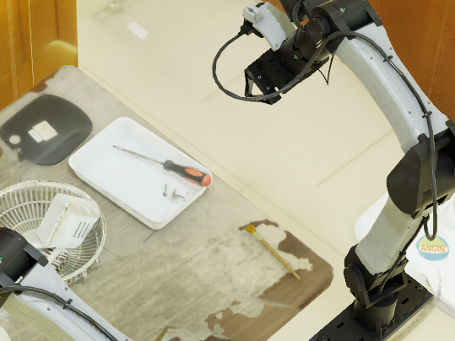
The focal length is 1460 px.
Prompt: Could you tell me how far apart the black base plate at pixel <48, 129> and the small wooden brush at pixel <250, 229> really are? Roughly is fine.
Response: 0.4 m

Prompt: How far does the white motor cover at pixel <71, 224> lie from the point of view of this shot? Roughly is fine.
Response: 2.3 m

